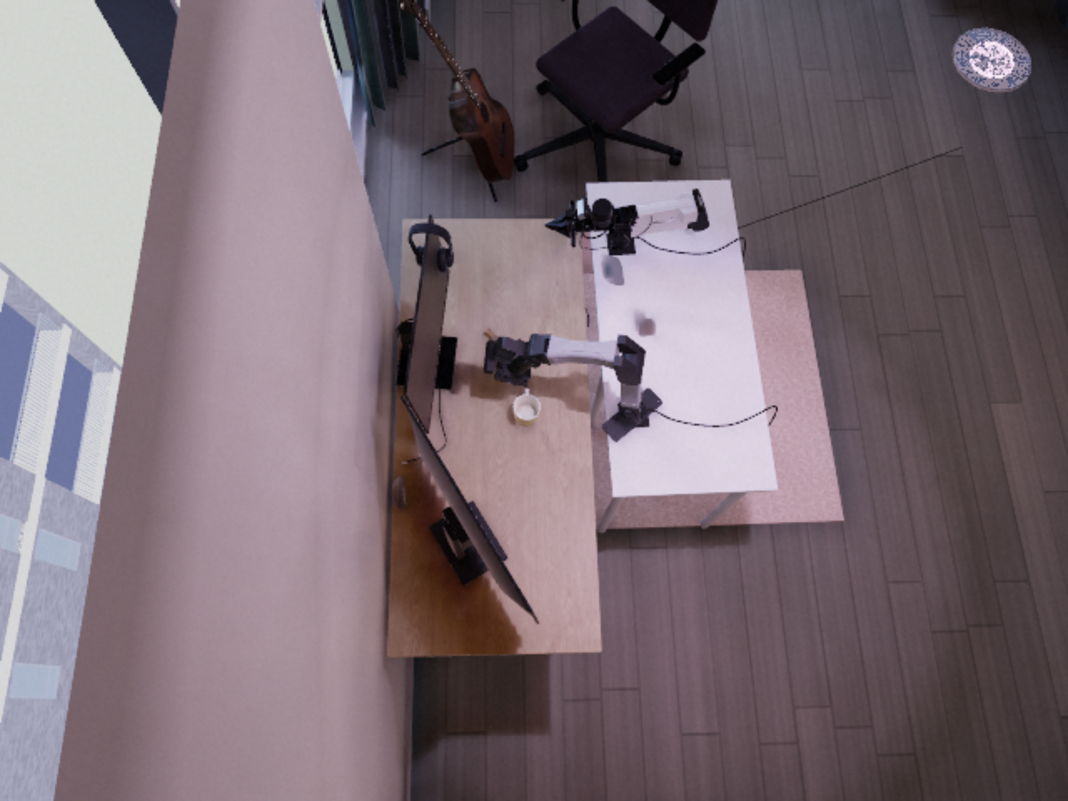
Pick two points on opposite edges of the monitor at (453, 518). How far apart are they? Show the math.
True size ≈ 14.8 cm
Opposite edges: (432, 531), (476, 505)
Size in the image = √((476 − 432)² + (531 − 505)²) = 51 px
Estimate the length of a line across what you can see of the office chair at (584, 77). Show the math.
True size ≈ 57.2 cm
Opposite edges: (535, 67), (674, 98)
Size in the image = √((674 − 535)² + (98 − 67)²) = 142 px
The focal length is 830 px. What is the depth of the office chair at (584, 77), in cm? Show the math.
Distance from the camera = focal length × true size / size in the image = 830 × 57.2 / 142 = 334.3 cm
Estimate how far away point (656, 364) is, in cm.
261.3
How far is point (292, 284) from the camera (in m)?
1.365
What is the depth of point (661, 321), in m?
2.666
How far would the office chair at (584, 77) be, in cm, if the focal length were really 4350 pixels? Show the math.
Distance from the camera = focal length × true size / size in the image = 4350 × 57.2 / 142 = 1752.3 cm
